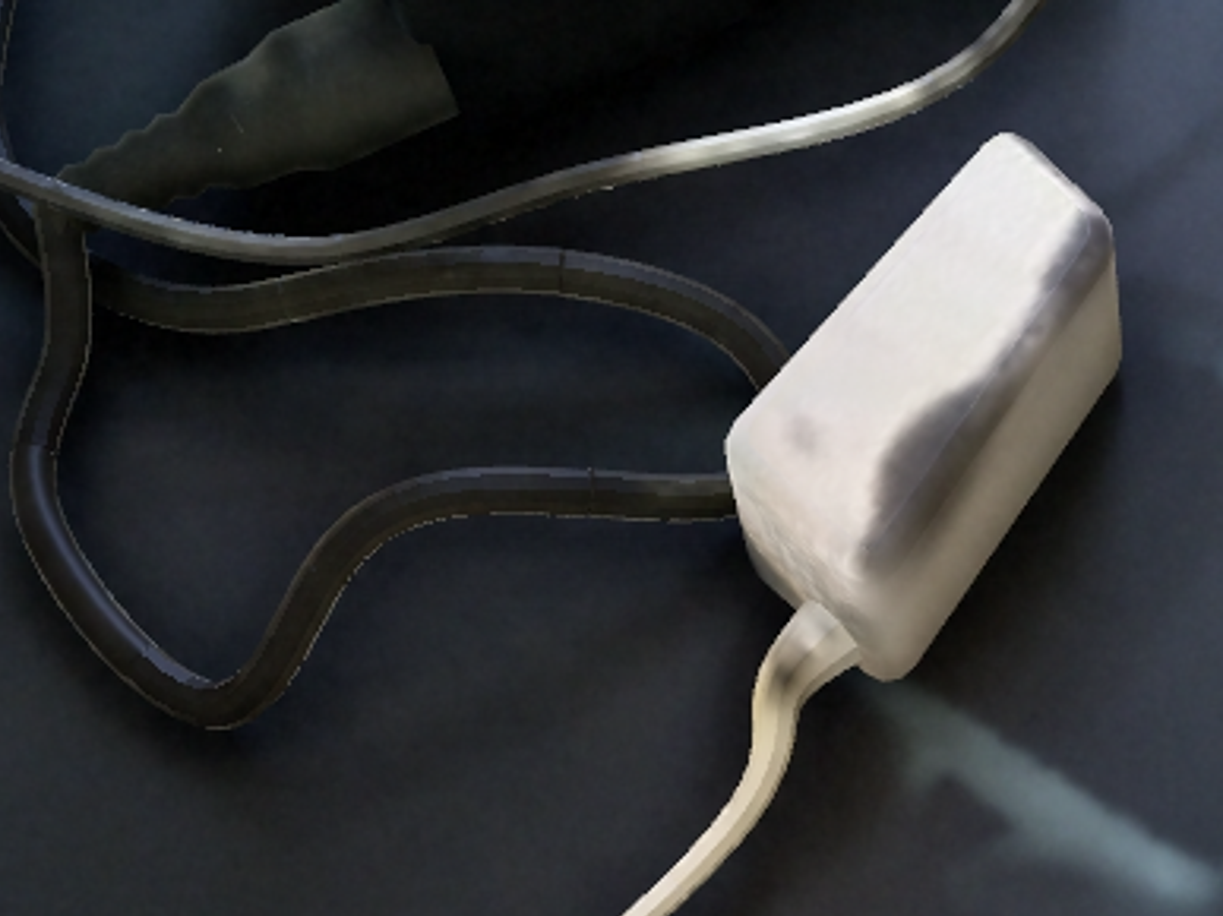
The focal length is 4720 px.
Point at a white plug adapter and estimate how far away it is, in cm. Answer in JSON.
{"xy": [1006, 326], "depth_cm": 57.4}
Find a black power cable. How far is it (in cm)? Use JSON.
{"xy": [434, 225], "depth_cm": 59.5}
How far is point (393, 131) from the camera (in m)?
0.610
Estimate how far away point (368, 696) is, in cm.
59.2
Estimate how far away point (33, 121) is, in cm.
63.6
